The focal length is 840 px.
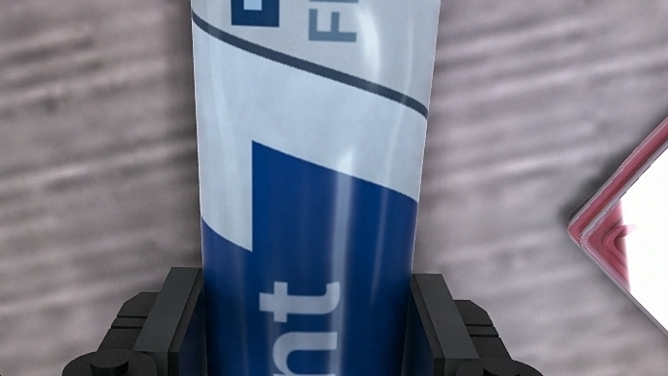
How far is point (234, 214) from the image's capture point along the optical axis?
0.14 metres

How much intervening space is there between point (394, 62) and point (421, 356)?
4.7cm

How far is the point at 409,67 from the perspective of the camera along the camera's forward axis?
0.444 feet

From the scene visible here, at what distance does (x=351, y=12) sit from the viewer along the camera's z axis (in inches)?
5.17

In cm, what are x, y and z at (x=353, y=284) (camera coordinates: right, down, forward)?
(0.3, 1.6, 13.8)

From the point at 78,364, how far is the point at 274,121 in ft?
0.15

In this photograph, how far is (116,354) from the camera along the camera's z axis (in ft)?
0.37

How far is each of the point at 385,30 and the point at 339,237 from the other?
3.4cm

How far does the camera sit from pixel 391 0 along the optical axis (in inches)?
5.21

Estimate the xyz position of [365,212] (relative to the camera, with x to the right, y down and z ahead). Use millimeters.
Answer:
(5, 4, 137)

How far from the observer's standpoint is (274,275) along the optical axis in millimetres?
137

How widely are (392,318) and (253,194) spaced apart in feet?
0.11

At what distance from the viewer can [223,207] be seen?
138 millimetres

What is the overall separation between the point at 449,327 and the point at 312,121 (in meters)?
0.04

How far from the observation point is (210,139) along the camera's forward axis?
138mm

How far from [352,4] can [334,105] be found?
0.053 ft

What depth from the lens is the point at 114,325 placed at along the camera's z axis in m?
0.14

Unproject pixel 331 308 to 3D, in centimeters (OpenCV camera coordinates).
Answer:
(0.0, 2.0, 13.7)
